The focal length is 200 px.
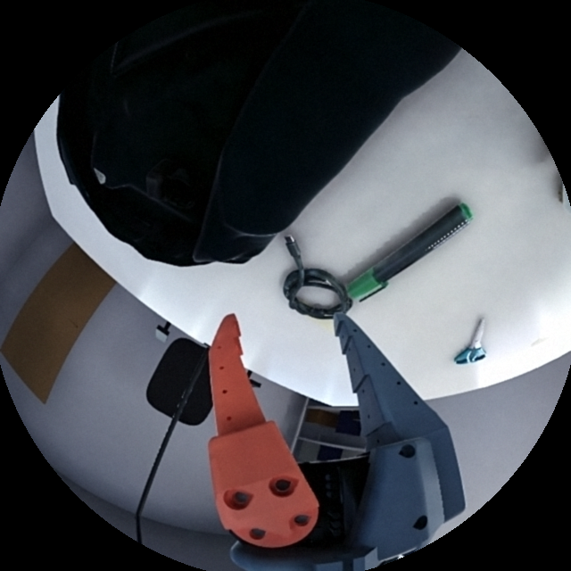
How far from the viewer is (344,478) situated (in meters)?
0.03

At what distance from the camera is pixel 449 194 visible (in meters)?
0.10

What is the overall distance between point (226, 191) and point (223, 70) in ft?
0.30

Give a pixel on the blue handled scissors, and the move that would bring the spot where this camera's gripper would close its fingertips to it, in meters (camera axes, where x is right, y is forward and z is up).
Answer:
[476, 342], offset (0.250, 0.081, -0.062)

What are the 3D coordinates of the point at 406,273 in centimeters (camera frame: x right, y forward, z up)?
(11.0, 16.3, 1.1)

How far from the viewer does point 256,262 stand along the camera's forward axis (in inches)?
8.36

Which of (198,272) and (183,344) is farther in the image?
(183,344)

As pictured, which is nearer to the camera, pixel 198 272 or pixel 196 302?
pixel 198 272

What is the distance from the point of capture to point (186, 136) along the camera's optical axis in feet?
0.39

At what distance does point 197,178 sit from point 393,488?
198 millimetres

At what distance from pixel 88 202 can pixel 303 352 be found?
386 millimetres

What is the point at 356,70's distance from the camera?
0.04 m

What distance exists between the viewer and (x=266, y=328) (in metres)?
0.32

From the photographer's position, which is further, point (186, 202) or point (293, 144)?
point (186, 202)

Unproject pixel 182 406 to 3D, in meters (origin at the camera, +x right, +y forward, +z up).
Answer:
(-0.256, 0.400, -0.300)

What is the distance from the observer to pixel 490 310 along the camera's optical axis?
150 millimetres

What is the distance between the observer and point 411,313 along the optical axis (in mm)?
197

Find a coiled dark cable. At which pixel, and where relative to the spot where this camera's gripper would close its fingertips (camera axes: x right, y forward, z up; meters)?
(348, 303), offset (0.054, 0.101, -0.004)

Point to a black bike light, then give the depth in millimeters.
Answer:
(168, 176), 125 millimeters

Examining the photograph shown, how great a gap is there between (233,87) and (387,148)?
0.11 metres
